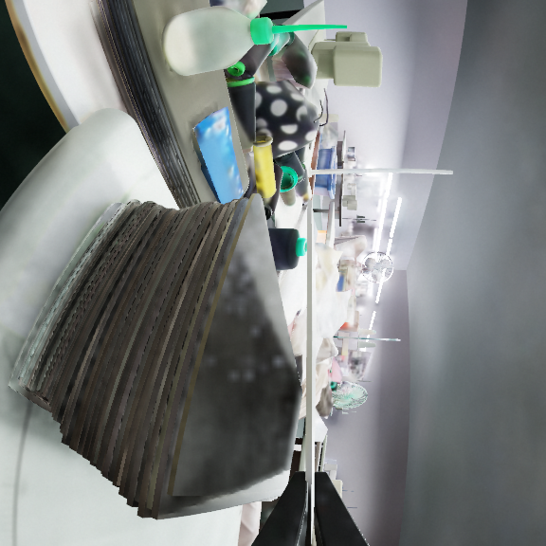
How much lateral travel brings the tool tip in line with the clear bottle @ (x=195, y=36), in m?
left by 0.096
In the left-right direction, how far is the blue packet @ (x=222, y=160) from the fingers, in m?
left by 0.105
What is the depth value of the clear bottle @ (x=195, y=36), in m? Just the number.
0.176
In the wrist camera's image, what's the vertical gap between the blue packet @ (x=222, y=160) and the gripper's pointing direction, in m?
up by 0.134
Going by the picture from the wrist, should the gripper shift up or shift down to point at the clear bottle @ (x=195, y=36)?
up
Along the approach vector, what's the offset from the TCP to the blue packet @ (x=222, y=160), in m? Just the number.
0.281
